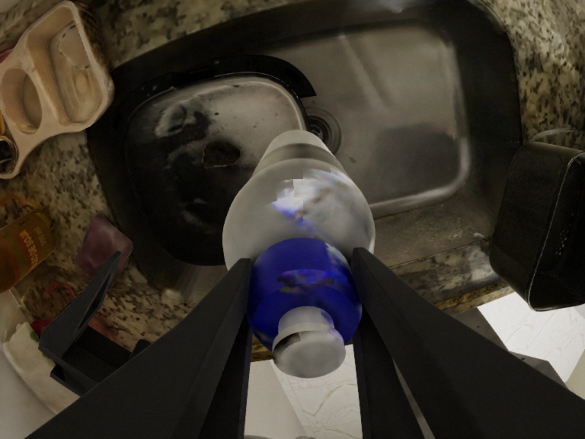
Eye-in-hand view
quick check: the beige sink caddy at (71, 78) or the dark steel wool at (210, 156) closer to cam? the beige sink caddy
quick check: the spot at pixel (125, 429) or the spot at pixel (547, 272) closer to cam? the spot at pixel (125, 429)
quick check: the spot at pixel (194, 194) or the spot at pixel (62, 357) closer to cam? the spot at pixel (62, 357)
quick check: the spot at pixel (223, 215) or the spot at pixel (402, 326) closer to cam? the spot at pixel (402, 326)
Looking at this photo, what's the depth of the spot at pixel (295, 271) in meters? 0.064 metres
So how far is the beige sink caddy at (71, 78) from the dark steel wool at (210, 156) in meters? 0.229 metres
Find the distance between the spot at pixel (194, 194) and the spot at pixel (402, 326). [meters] 0.470 metres
